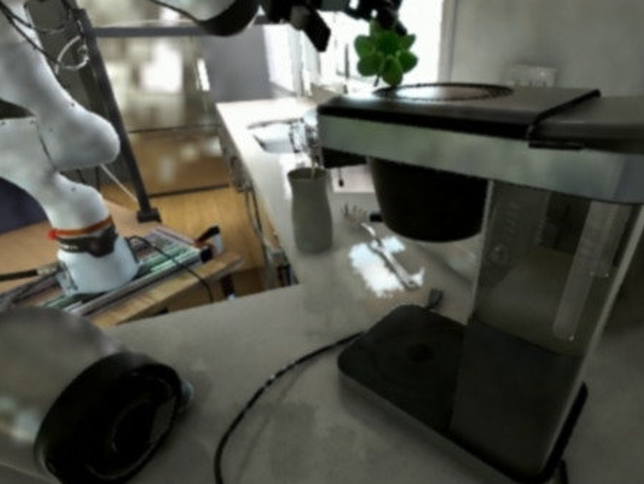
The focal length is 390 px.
Using depth, how far is the metal pitcher @ (303, 218) from the surface at (381, 259)?
(A) 17.5 cm
(B) 30.5 cm
(C) 53.3 cm
(D) 93.1 cm
=> (A) 17.5 cm
So how far away from us is the metal pitcher @ (303, 218) in this picture?
(A) 396.1 cm
(B) 230.0 cm
(C) 77.5 cm
(D) 133.5 cm
=> (C) 77.5 cm
Give the depth of the surface at (62, 464) relative to the camera.
(A) 20.6 cm
(B) 35.8 cm
=> (B) 35.8 cm
How far is the surface at (172, 301) from the surface at (169, 418)?
(A) 64.2 cm
(B) 35.6 cm
=> (A) 64.2 cm
